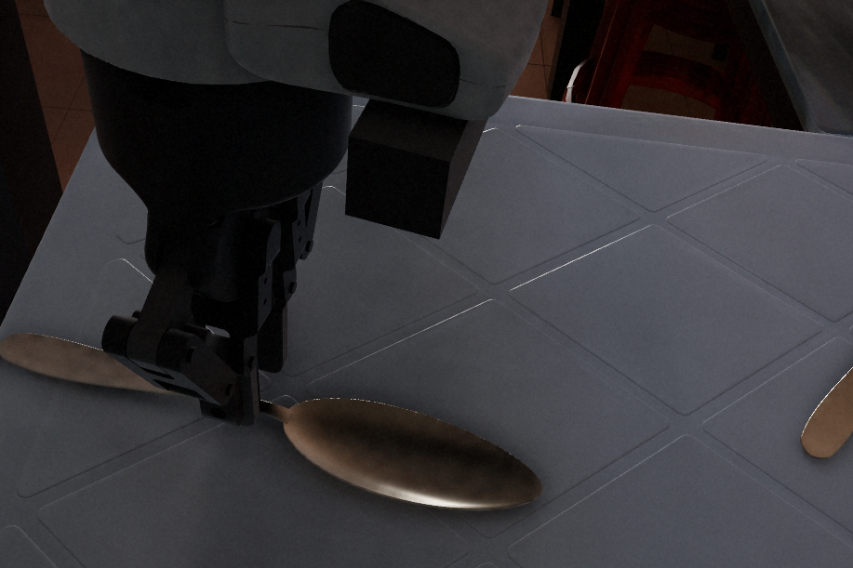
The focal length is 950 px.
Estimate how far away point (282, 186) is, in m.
0.27
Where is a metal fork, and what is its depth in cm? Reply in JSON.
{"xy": [833, 428], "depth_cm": 43.1}
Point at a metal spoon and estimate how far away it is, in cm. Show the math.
Location: (484, 472)
Opposite edges: (273, 418), (541, 494)
Apparent size = sqrt((541 - 273)^2 + (494 - 418)^2) = 279 px
Actual size ≈ 11.2 cm
Depth = focal length * actual size / apparent size = 950 * 11.2 / 279 = 38.1 cm
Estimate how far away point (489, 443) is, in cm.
39.0
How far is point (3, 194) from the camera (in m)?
1.13
